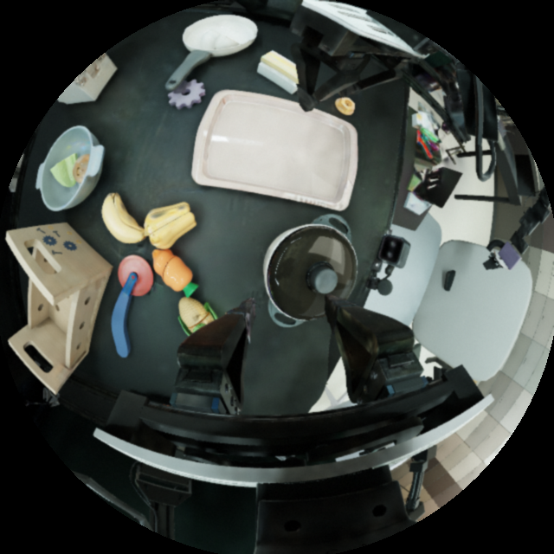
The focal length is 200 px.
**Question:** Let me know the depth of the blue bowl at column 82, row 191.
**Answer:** 13.9 centimetres

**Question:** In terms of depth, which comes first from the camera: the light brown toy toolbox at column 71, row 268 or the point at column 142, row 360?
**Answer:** The light brown toy toolbox at column 71, row 268

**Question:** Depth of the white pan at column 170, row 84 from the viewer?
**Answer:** 13.2 centimetres

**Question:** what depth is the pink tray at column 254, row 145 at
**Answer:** 21.3 centimetres

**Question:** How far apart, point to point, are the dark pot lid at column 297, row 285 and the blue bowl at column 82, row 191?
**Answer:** 29.6 centimetres

